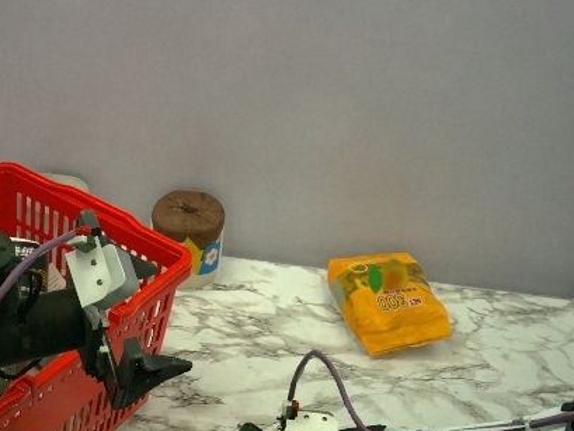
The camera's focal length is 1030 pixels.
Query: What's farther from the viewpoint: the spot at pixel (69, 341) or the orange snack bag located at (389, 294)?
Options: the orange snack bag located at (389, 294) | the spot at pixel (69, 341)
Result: the orange snack bag located at (389, 294)
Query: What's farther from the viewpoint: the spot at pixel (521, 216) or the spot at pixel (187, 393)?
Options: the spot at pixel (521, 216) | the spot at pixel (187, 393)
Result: the spot at pixel (521, 216)
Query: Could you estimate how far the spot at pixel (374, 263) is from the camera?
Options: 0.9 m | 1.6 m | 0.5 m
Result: 1.6 m
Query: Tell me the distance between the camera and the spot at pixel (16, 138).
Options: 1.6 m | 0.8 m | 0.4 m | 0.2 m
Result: 1.6 m
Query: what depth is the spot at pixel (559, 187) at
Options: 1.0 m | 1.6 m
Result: 1.6 m
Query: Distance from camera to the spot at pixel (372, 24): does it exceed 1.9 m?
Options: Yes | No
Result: No
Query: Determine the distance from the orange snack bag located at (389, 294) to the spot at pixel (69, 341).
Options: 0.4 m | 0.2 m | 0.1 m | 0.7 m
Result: 0.7 m
